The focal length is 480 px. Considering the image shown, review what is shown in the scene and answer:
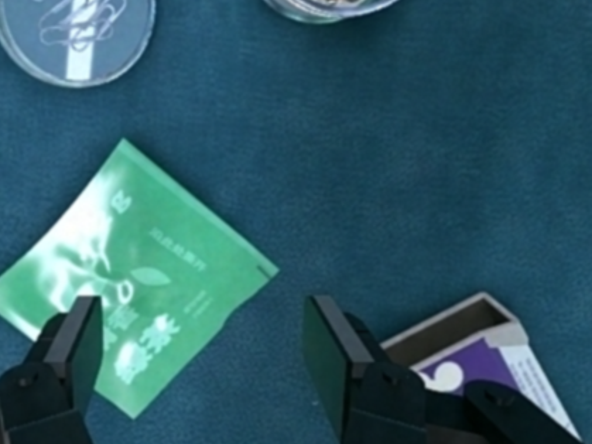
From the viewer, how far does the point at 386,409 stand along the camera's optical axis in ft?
0.342

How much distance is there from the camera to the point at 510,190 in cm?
22.6

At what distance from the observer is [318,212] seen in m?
0.210

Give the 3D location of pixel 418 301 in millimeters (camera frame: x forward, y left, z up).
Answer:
(233, -48, -32)

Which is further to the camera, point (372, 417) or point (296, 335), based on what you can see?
point (296, 335)

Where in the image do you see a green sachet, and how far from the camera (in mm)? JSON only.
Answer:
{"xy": [125, 239], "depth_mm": 184}

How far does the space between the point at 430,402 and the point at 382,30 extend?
0.135 meters

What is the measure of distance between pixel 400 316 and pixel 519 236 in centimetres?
6.0

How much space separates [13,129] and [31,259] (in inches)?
2.10

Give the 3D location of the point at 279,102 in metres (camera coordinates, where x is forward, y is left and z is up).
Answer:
(0.191, 0.009, 0.048)

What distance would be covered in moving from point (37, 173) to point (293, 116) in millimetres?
106

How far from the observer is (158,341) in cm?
21.0

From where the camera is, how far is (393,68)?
0.197 metres

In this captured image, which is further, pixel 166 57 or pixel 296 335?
pixel 296 335

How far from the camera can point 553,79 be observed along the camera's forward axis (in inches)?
8.44

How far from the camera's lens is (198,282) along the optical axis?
0.666 feet

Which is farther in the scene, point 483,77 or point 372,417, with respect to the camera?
point 483,77

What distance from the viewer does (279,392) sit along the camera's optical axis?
0.233 m
